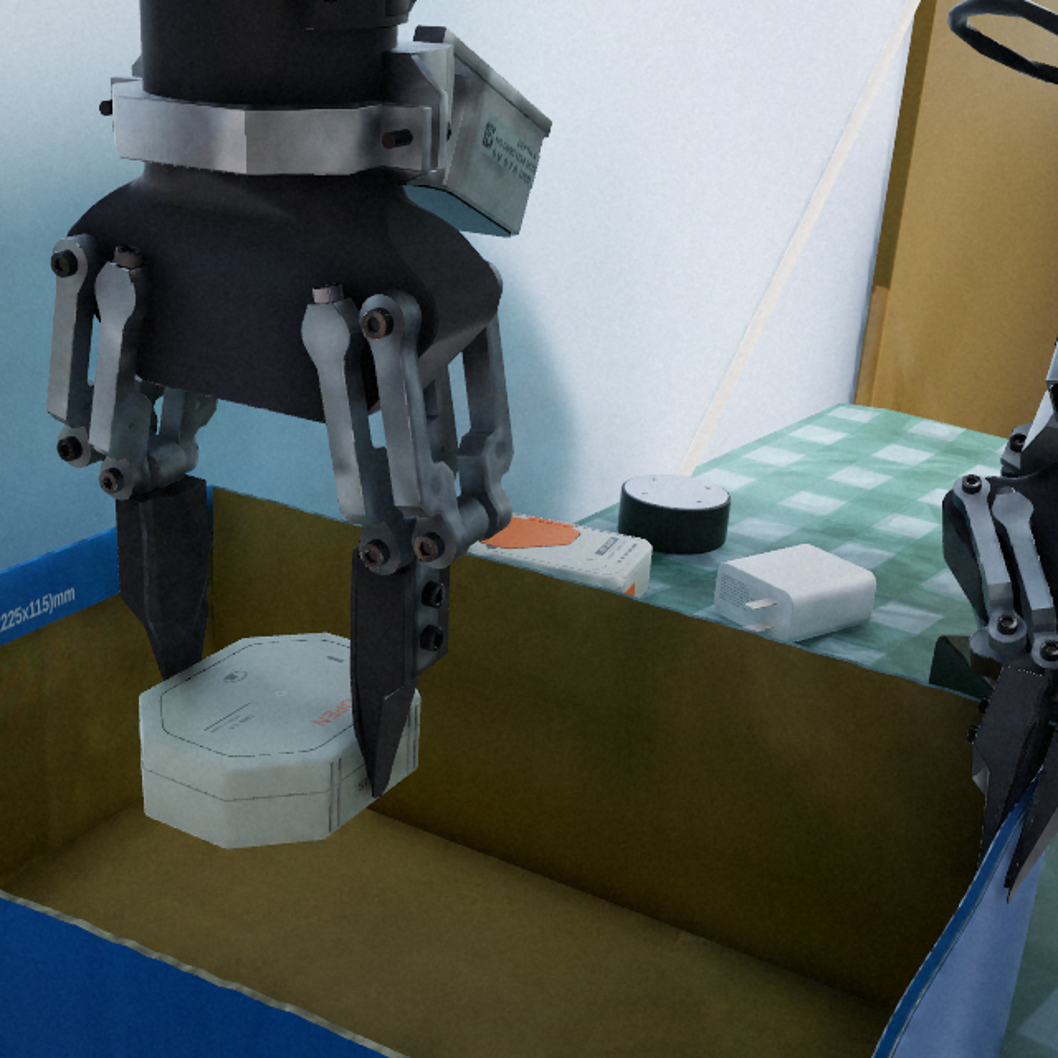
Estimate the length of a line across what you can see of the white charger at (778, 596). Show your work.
Physical size ≈ 7.9 cm
Edges: (717, 611), (874, 575)
Apparent size = √((874 − 717)² + (611 − 575)²) = 161 px
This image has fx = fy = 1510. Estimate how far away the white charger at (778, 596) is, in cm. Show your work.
Distance = focal length × physical size ÷ apparent size = 1510 × 7.9 ÷ 161 = 74.1 cm
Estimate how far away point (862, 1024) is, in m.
0.474
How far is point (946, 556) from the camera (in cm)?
45.4
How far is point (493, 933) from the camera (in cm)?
51.1
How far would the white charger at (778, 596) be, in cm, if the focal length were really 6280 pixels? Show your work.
Distance = focal length × physical size ÷ apparent size = 6280 × 7.9 ÷ 161 = 308.1 cm
